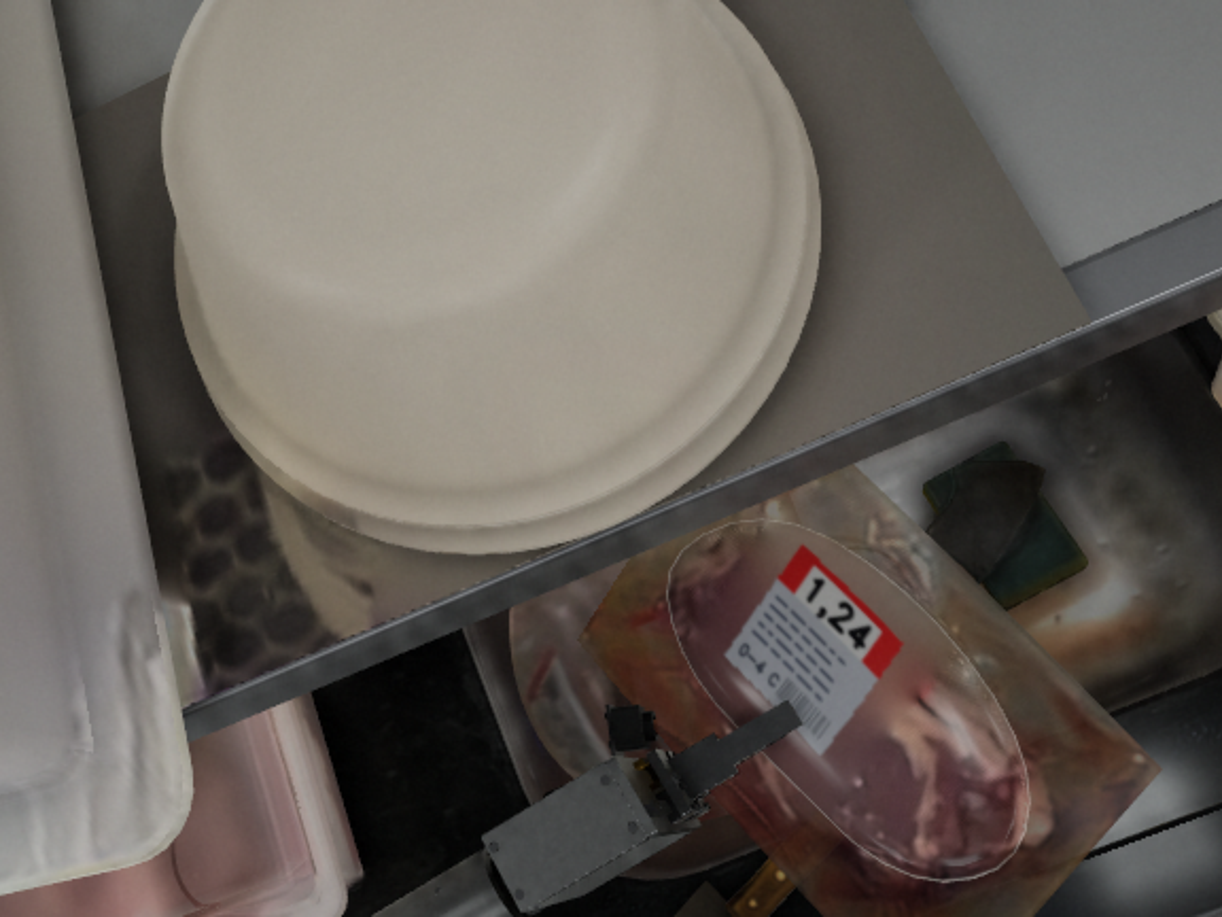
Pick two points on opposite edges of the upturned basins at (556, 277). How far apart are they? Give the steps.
True size ≈ 17.1 cm
Edges: (176, 277), (816, 277)
Size in pixels = 816 − 176 = 640 px
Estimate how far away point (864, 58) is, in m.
0.409
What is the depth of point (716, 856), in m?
1.118
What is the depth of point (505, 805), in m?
1.006
